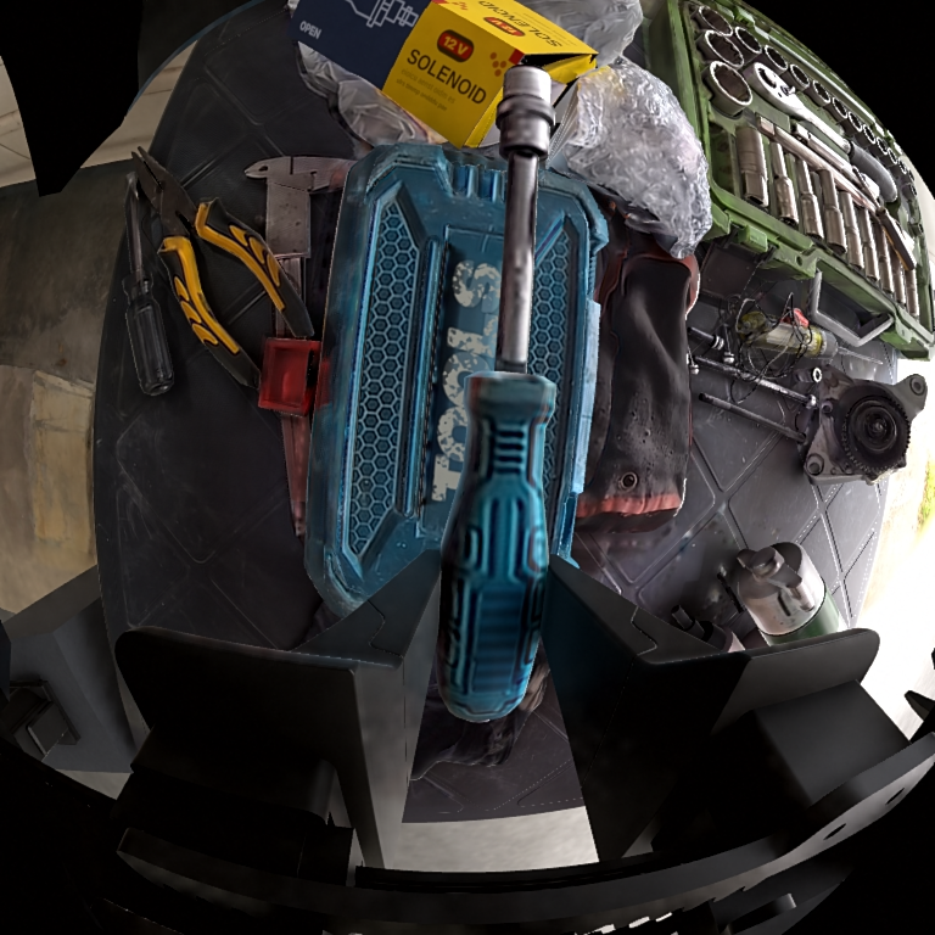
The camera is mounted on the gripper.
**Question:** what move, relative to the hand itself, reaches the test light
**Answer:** Travel 245 millimetres to the right, 79 millimetres up and 182 millimetres forward.

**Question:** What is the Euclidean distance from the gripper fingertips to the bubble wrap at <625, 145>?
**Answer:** Approximately 213 millimetres.

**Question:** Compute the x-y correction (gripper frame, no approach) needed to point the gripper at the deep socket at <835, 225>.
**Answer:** In gripper coordinates, pointing the fingers straight at the deep socket at <835, 225> calls for a shift of 300 millimetres to the right and 170 millimetres up.

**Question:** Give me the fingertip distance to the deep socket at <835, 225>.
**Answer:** The deep socket at <835, 225> is 390 millimetres away.

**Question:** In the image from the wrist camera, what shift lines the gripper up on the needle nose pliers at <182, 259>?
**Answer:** That's 161 millimetres to the left and 109 millimetres up.

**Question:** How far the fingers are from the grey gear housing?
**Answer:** Estimated at 354 millimetres.

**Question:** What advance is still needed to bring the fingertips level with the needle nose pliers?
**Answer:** About 134 millimetres, forward only.

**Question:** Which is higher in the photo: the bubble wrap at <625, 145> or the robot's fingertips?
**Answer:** In the photo, the bubble wrap at <625, 145> appears higher than the robot's fingertips.

